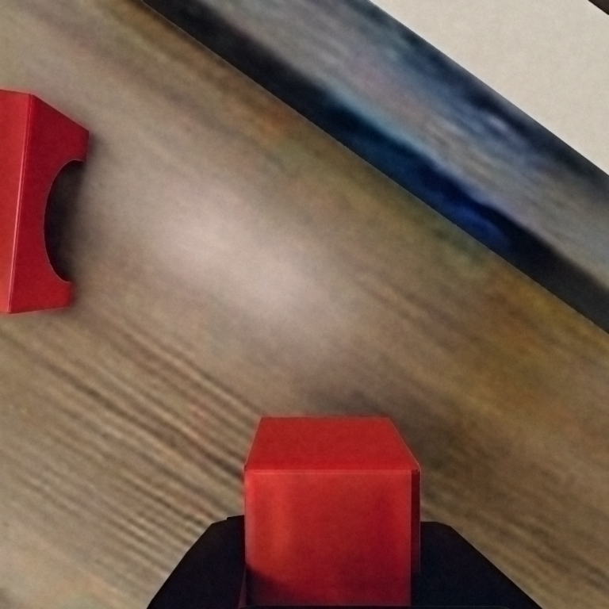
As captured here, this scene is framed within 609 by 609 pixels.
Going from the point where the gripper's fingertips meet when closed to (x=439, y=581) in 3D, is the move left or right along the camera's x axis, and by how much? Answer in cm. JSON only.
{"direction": "right", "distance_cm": 1.8}

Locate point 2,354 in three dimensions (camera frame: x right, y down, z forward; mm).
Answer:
(-105, 18, 150)

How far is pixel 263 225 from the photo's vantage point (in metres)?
0.146

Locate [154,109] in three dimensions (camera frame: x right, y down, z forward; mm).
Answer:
(-50, -65, 144)

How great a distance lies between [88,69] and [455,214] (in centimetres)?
13.3

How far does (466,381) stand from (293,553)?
0.097 m

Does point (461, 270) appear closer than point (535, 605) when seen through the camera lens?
No

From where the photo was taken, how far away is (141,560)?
154mm

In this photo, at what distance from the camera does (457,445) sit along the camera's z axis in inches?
5.95

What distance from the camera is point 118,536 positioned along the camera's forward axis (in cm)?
15.4

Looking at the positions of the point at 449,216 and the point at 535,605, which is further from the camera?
the point at 449,216

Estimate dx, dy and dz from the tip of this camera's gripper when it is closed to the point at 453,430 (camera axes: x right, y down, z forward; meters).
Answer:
(0.047, -0.014, 0.054)

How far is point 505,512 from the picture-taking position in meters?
0.153

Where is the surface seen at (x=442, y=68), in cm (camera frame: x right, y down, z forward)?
(4.7, -8.0, 14.6)

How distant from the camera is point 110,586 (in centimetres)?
15.5

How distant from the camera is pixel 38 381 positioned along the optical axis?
15.0 cm

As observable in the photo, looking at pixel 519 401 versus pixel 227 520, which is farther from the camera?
pixel 519 401

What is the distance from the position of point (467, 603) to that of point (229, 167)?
0.131 meters

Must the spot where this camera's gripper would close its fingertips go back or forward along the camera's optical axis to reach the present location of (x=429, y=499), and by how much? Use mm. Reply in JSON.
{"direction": "forward", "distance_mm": 55}

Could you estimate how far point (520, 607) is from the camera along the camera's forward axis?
0.066m

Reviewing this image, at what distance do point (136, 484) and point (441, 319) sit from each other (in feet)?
0.399

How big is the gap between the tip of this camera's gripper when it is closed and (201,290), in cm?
9.0

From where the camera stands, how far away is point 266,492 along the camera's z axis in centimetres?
7.4

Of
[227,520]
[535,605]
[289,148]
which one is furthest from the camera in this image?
[289,148]

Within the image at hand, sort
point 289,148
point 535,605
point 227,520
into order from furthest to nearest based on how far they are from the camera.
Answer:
point 289,148 > point 227,520 > point 535,605

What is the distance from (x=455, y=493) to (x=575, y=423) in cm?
4.8

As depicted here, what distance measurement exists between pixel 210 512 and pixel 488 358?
0.367ft
